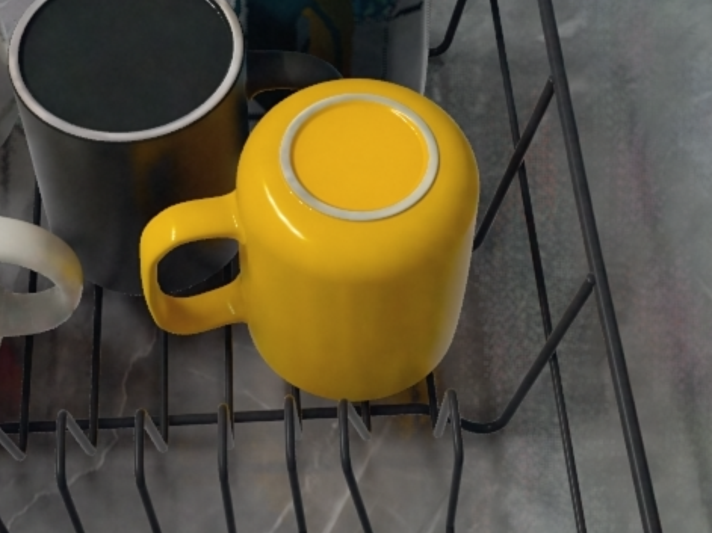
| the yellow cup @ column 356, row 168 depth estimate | 44.9 cm |
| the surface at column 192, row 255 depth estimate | 51.8 cm |
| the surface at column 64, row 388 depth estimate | 54.4 cm |
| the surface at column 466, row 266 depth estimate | 47.9 cm |
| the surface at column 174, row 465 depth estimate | 52.9 cm |
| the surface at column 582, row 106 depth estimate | 62.5 cm |
